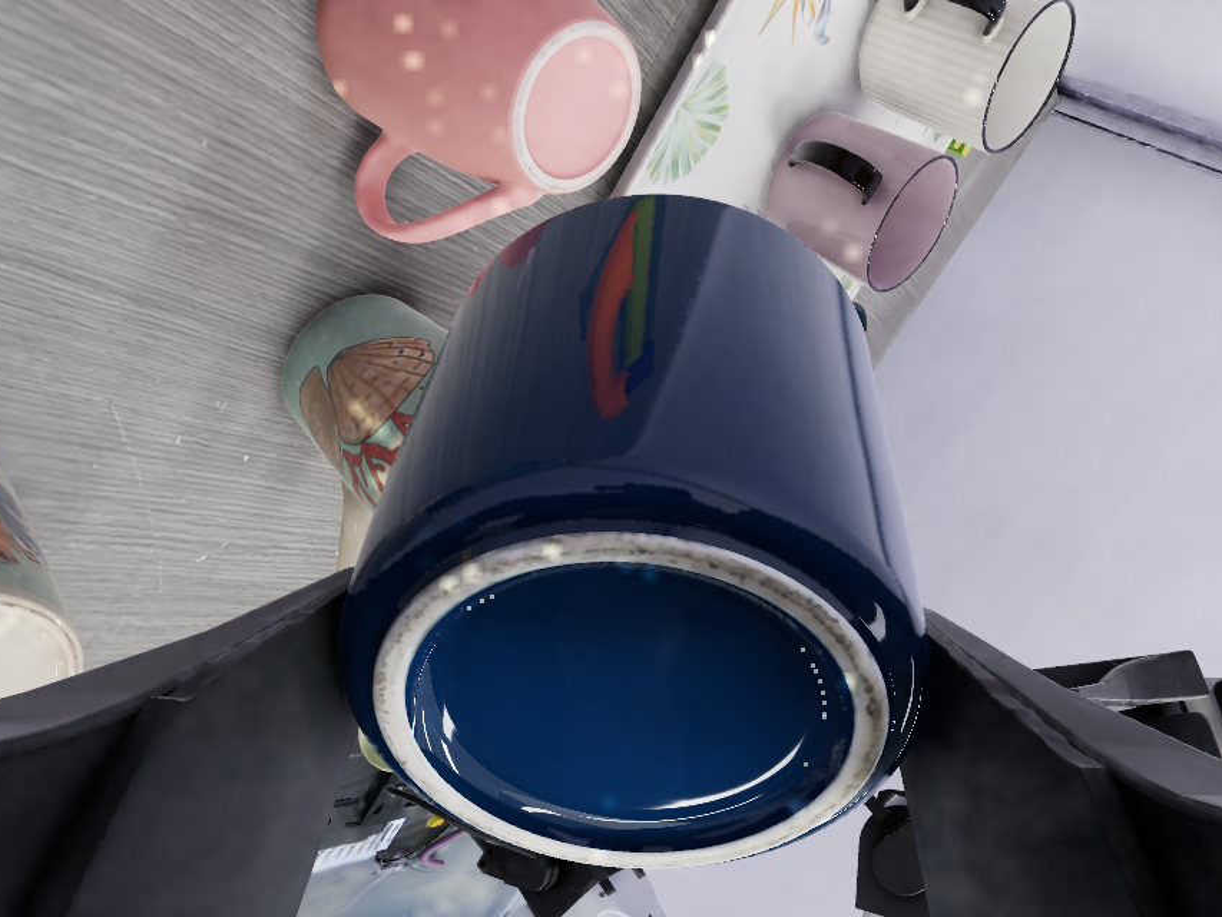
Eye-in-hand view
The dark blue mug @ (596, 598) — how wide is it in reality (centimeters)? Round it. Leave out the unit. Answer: 8
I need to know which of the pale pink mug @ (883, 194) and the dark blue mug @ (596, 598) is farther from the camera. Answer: pale pink mug
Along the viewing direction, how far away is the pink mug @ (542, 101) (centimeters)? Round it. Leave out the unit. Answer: 30
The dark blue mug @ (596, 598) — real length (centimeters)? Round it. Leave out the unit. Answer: 11
